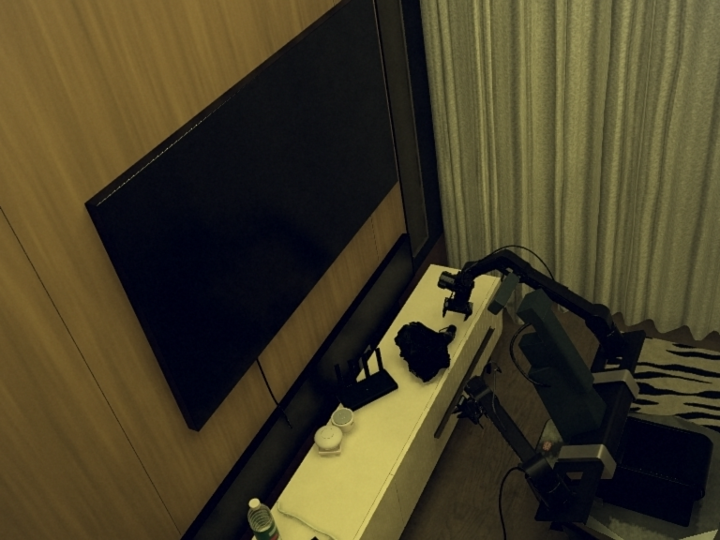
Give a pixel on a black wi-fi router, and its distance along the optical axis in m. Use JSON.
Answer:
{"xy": [374, 392], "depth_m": 2.617}

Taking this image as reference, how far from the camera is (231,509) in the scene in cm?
220.6

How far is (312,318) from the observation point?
2.489 metres

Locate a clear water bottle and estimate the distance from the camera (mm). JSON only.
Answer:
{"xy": [263, 531], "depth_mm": 2115}

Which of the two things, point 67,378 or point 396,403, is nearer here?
point 67,378

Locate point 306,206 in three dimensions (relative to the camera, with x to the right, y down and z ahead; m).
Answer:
(-0.164, -0.193, 2.246)

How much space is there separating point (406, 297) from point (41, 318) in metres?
1.881

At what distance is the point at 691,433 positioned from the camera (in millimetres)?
2328

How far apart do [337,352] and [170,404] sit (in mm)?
831

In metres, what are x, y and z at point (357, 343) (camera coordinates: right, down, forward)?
(-0.009, 0.277, 2.767)

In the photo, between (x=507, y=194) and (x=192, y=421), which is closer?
(x=192, y=421)

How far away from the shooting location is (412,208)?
9.964 feet

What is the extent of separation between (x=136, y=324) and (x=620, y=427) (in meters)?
1.492

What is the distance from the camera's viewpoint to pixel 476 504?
272.3cm

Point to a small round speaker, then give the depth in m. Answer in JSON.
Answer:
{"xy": [346, 417], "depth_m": 2.513}

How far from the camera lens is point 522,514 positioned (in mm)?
2665

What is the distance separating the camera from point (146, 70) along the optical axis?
5.331 ft

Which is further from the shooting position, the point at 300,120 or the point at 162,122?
the point at 300,120

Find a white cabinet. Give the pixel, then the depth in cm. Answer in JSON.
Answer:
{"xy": [438, 412], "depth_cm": 264.6}

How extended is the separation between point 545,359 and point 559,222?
3.531 feet

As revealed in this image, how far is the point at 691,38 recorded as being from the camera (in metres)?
2.466
